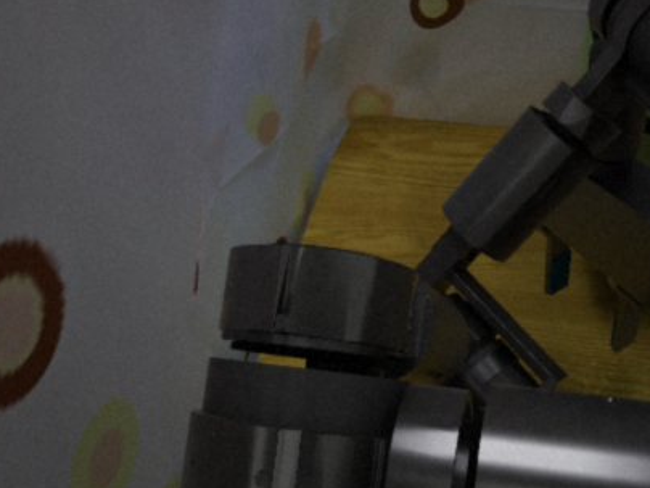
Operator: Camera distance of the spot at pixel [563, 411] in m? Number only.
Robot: 0.278
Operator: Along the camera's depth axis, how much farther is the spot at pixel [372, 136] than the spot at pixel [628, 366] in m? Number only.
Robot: 0.299
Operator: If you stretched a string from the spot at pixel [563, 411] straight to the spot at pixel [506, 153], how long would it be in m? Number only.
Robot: 0.297
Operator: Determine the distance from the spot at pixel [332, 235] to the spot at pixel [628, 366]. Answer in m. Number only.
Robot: 0.381
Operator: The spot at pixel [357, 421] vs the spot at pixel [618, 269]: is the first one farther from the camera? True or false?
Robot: False.
